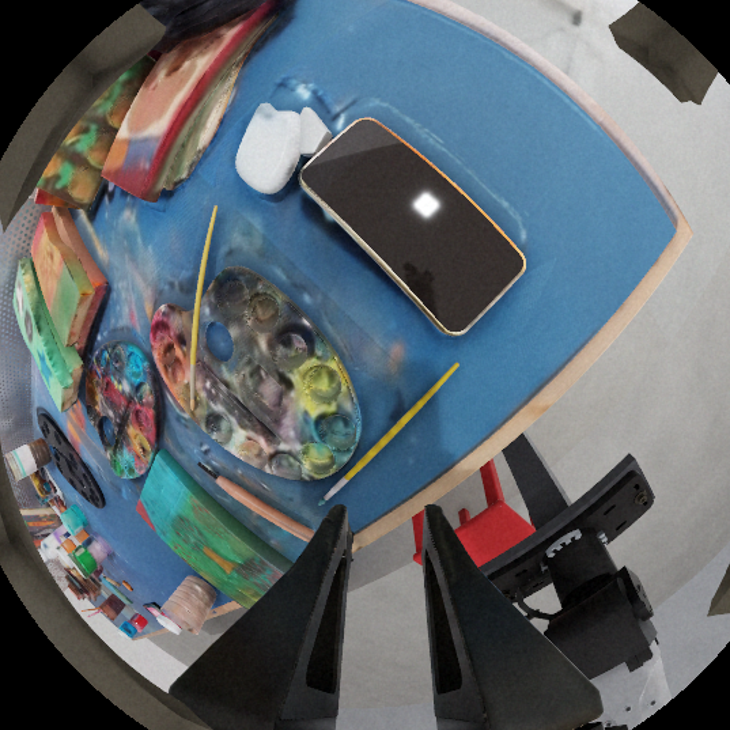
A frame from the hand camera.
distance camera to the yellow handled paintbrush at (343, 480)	9 inches
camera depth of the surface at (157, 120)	6 inches
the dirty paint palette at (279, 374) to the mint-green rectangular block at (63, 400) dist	11 inches
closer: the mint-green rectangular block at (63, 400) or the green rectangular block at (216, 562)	the mint-green rectangular block
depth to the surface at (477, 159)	6 inches
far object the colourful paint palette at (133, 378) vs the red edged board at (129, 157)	the colourful paint palette
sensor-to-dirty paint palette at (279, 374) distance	8 inches
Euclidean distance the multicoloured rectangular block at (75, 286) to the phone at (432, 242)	14 inches
